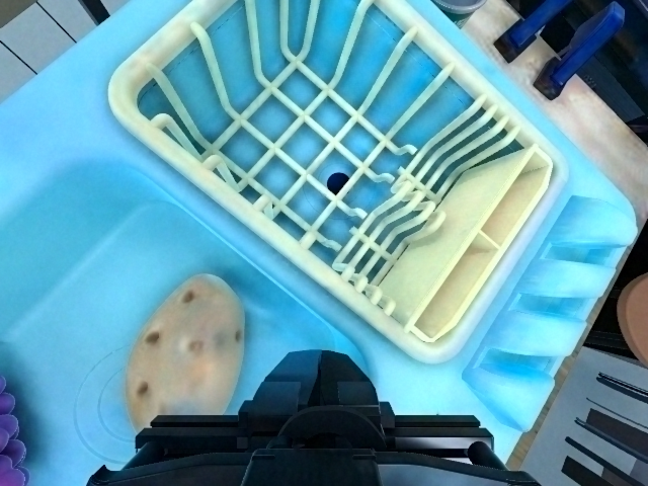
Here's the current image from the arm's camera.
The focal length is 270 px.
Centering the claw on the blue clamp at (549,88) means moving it 20.4cm to the right and 20.5cm up.
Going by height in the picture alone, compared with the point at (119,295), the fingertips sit lower.
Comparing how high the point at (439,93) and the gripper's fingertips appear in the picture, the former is higher.
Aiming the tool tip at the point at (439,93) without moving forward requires 6.4cm to the right and 14.2cm up.
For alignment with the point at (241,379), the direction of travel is left.
